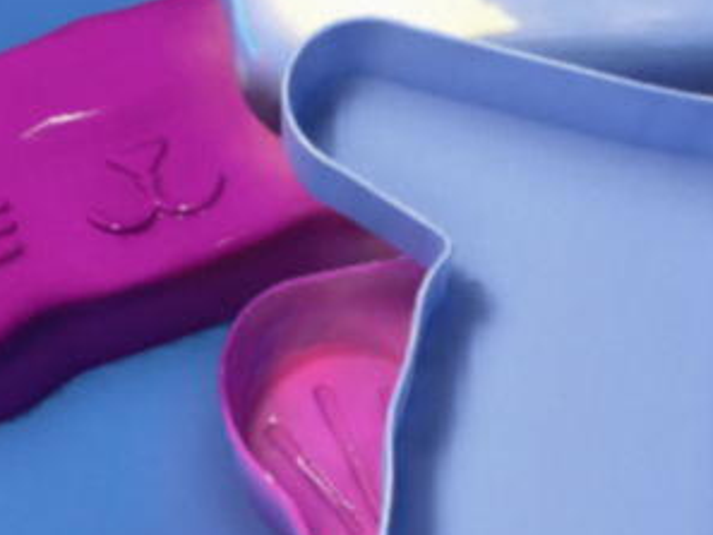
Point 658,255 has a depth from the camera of 25 centimetres.
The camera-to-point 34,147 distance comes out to 28 centimetres.
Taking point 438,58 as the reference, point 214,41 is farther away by 4 centimetres.
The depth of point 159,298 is 27 centimetres.
